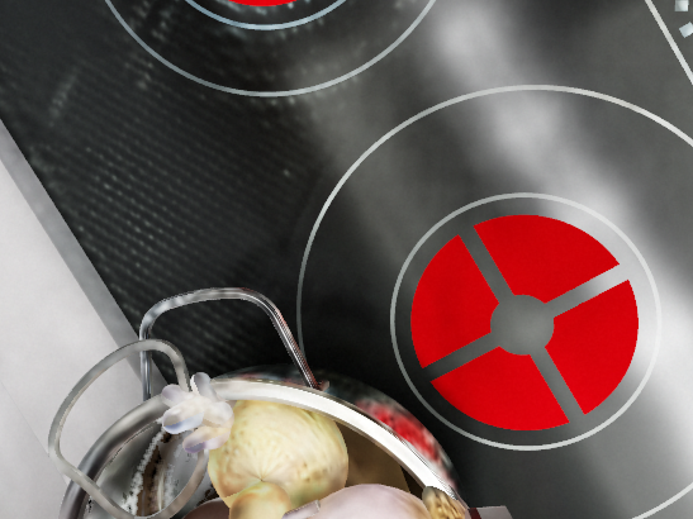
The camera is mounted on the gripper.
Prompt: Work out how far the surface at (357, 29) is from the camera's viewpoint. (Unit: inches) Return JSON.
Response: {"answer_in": 7.5}

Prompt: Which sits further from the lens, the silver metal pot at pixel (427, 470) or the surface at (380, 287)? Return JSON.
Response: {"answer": "surface at (380, 287)"}

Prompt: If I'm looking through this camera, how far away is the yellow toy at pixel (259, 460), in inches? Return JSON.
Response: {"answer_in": 6.8}

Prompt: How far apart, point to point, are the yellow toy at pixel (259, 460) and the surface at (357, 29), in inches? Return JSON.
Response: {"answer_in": 3.7}

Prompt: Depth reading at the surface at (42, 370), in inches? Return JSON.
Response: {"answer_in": 9.1}

